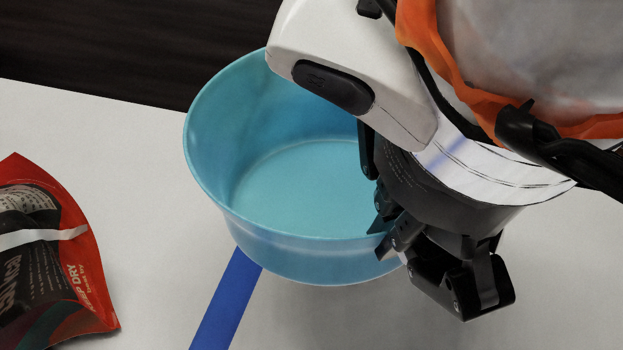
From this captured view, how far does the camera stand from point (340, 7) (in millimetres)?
352

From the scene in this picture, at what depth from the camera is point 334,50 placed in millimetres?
345

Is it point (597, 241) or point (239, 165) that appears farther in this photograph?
point (597, 241)

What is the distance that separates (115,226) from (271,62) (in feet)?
1.240

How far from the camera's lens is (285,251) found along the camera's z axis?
556 millimetres

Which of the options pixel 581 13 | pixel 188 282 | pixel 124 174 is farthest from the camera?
pixel 124 174

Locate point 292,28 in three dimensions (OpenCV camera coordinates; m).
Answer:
(-0.007, -0.051, 0.351)

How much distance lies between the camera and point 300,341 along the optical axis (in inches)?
25.07

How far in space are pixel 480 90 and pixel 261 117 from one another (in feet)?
1.142

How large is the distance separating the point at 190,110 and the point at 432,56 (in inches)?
11.83

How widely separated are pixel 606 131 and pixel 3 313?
1.387ft

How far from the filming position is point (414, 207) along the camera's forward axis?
40.9 centimetres

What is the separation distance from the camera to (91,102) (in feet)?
2.628

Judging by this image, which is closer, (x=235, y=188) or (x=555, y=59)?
(x=555, y=59)

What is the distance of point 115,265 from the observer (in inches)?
26.91

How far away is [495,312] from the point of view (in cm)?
65.0

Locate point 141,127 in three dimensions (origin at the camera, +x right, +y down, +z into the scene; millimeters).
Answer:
(-131, -37, 780)

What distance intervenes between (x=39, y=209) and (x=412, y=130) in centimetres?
35.8

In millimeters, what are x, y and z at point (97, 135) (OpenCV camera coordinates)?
(-164, -31, 775)

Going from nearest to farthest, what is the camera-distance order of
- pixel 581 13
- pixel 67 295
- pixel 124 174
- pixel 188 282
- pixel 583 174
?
1. pixel 581 13
2. pixel 583 174
3. pixel 67 295
4. pixel 188 282
5. pixel 124 174

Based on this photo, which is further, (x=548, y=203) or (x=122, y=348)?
(x=548, y=203)

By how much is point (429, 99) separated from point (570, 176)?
0.068m

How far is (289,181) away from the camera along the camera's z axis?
0.641m
